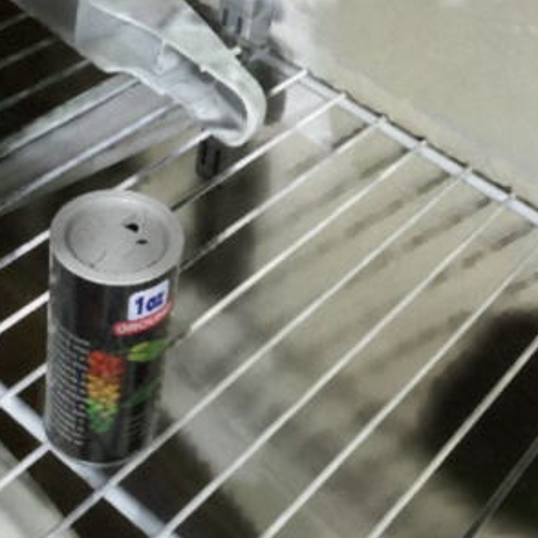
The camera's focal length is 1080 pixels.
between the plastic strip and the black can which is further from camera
The more distant is the plastic strip.
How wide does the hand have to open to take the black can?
Approximately 3.8 cm.
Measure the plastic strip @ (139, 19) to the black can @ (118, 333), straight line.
Approximately 22.8 cm.
